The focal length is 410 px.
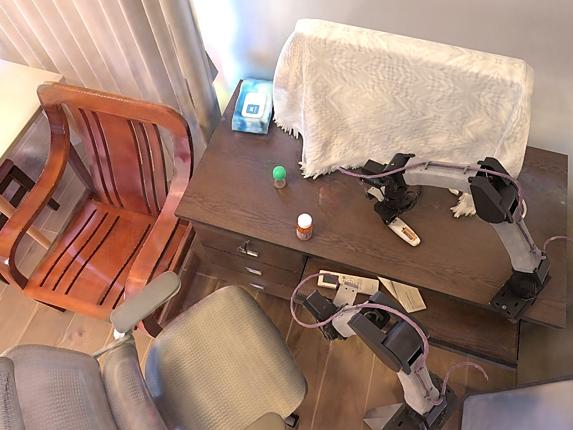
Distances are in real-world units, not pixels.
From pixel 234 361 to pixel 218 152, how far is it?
2.364 feet

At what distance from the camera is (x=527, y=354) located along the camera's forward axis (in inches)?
69.17

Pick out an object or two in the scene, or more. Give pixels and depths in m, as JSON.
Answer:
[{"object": "wooden furniture", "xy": [283, 291], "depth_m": 1.813}, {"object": "blue white wipes pack", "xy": [251, 116], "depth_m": 1.454}, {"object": "reddish wooden armchair", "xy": [94, 275], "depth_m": 1.670}, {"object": "small white remote control", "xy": [398, 224], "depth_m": 1.273}]

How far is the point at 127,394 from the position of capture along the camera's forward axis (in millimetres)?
1267

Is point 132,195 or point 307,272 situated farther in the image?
point 132,195

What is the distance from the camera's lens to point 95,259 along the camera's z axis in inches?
67.57

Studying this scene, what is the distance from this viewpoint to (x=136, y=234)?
1806 mm

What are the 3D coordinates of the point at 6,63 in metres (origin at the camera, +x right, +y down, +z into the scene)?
(-1.150, -0.619, 1.676)

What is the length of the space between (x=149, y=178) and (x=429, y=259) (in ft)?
3.686

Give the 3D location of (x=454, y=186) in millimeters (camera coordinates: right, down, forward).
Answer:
(396, -68, 967)

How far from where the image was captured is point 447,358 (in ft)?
5.993

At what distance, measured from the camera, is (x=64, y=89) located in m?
1.436

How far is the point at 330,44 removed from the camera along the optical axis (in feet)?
3.410

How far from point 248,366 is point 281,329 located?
1.689 feet

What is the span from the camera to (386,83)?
1.088 meters

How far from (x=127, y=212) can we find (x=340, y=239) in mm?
1070

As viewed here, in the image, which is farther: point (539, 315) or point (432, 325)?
point (432, 325)

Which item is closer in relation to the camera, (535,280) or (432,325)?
(535,280)
